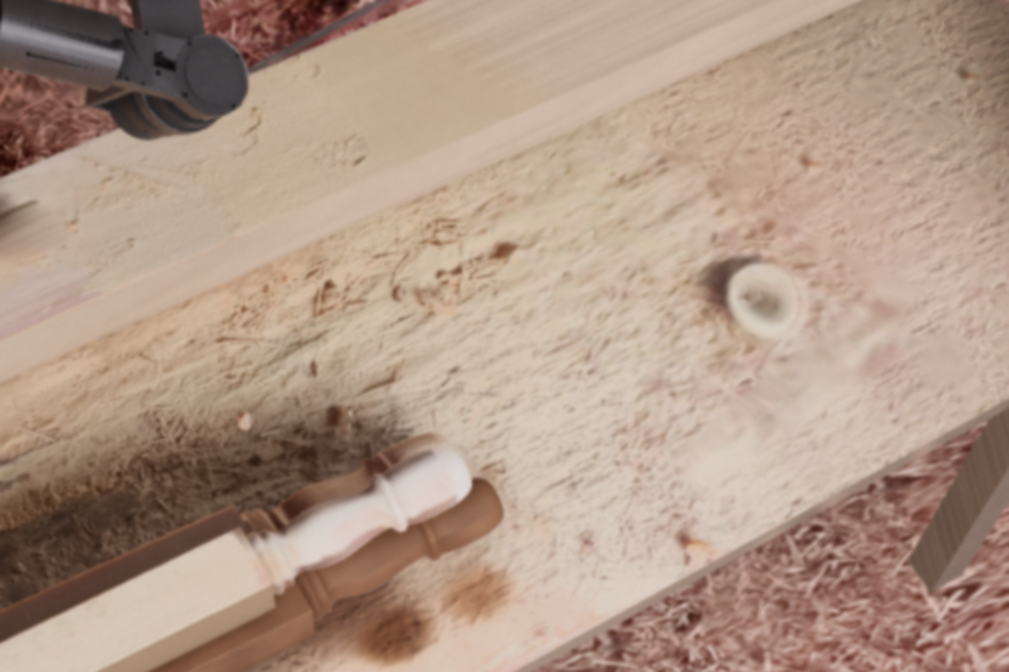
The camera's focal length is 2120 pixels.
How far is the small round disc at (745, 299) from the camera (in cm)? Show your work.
True span ≈ 10.2 cm
Opposite edges: (707, 299), (798, 299)
Span in the image = 798 − 707 = 91 px
Distance = focal length × true span / span in the image = 2120 × 10.2 / 91 = 237.6 cm
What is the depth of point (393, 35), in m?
2.318
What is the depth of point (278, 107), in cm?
226.0
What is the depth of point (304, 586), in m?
2.061
